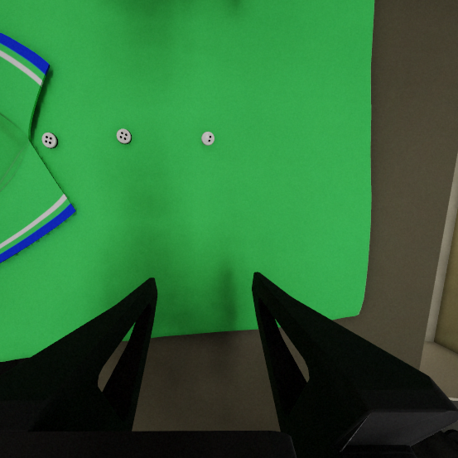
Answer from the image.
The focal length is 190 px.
what depth is the surface at (257,40) at
A. 71 mm
B. 147 mm
Answer:
B
what depth is the surface at (438,220) at
A. 34 mm
B. 57 mm
C. 165 mm
D. 97 mm
Answer:
C
L/R offset to the surface at (257,40) from the tips?
A. left by 40 mm
B. right by 40 mm
Answer:
B
L/R offset to the surface at (438,220) from the tips?
A. left by 201 mm
B. right by 201 mm
Answer:
B
